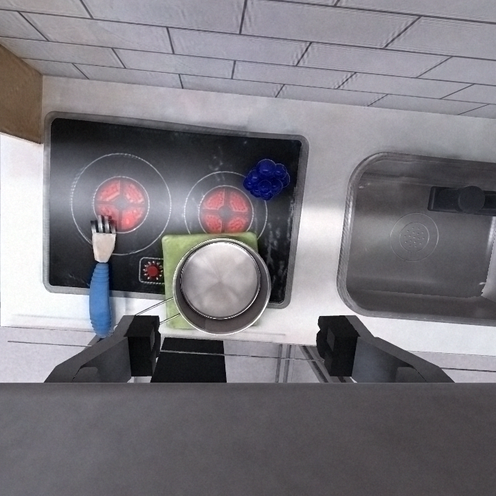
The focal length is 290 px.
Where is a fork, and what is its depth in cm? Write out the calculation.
Position in the image: (101, 282)
Endpoints: (101, 337), (103, 229)
Size in pixels = sqrt((103 - 101)^2 + (337 - 229)^2) = 108 px
Real size ≈ 12.2 cm
Depth = focal length * real size / size in pixels = 290 * 12.2 / 108 = 32.8 cm
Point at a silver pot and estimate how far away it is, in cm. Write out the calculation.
Position in the image: (229, 279)
Endpoints: (176, 267), (249, 326)
Size in pixels = sqrt((249 - 176)^2 + (326 - 267)^2) = 94 px
Real size ≈ 9.7 cm
Depth = focal length * real size / size in pixels = 290 * 9.7 / 94 = 29.9 cm
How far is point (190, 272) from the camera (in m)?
0.323
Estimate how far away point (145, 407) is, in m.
0.067
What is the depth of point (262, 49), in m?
0.219
